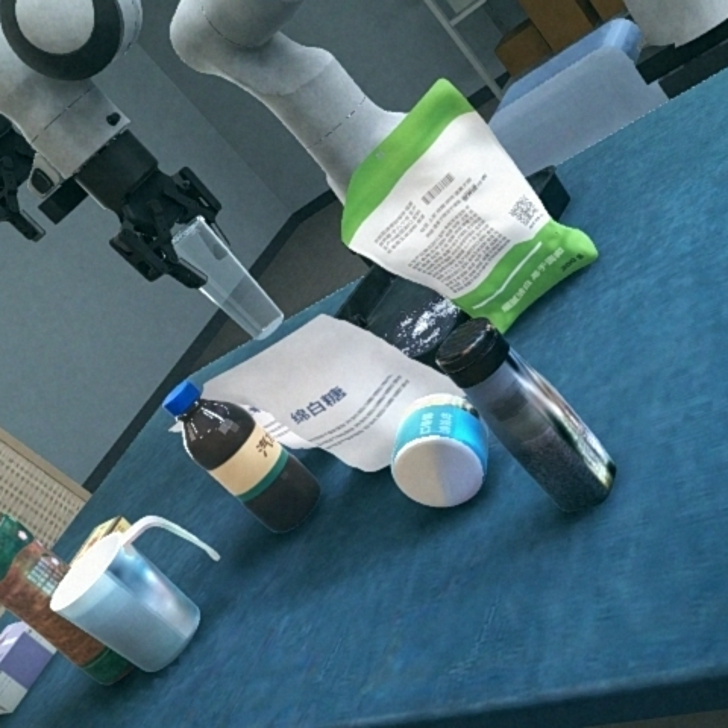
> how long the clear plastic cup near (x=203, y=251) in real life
0.135 meters.
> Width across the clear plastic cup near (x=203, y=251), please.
0.047 meters.
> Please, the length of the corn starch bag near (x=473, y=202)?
0.188 meters.
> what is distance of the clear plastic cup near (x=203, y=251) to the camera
0.988 meters.
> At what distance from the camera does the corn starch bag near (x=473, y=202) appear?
0.764 meters.
